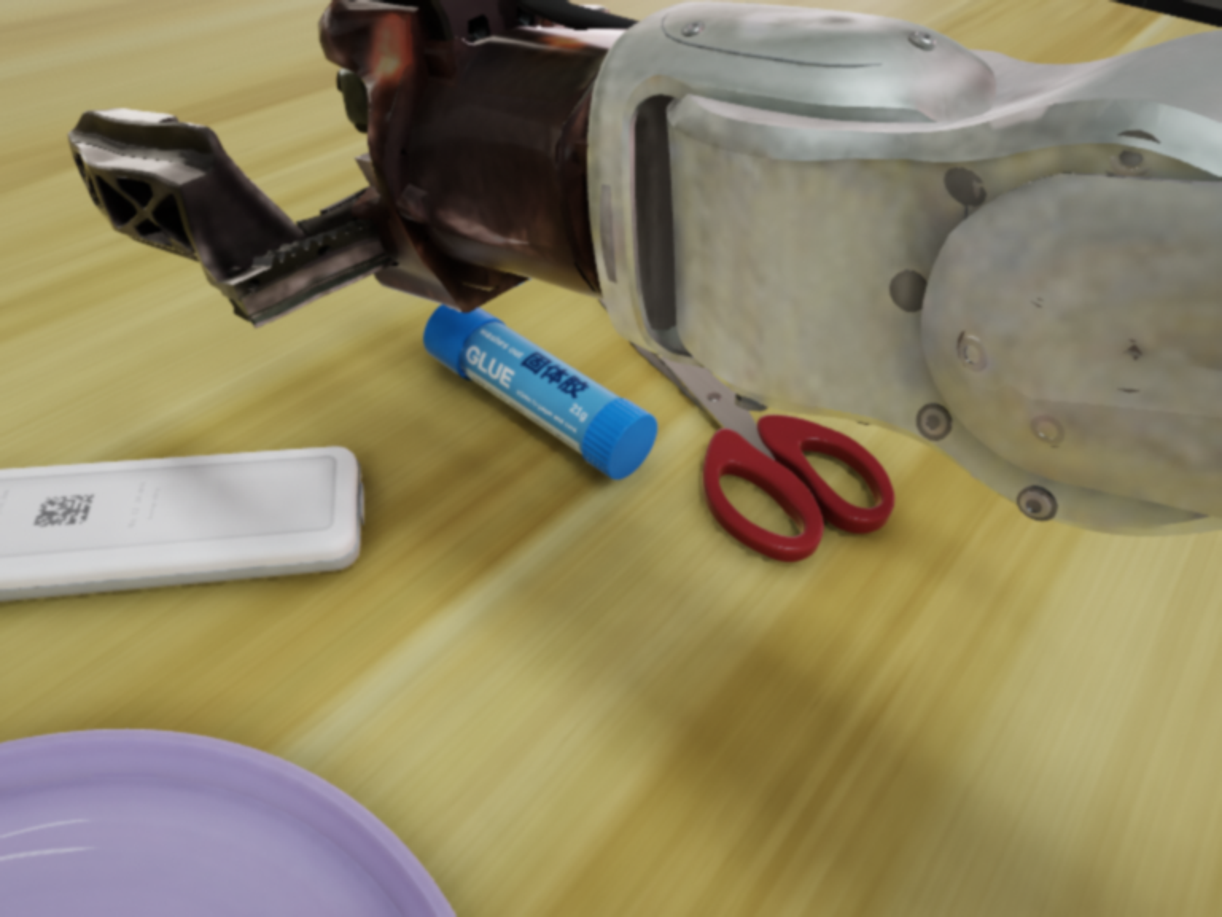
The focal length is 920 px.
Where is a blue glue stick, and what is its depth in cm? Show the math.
Location: (474, 338)
Edges: (521, 412), (557, 358)
Span in pixels = sqrt((557 - 521)^2 + (412 - 358)^2) = 65 px
Real span: about 2.3 cm
Depth = focal length * real span / span in pixels = 920 * 2.3 / 65 = 32.6 cm
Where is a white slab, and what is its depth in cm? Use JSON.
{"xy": [67, 534], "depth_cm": 27.1}
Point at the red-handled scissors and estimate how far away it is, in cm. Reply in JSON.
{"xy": [775, 454], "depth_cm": 33.0}
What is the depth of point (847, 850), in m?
0.230
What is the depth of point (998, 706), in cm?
26.5
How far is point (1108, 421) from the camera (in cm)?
10.7
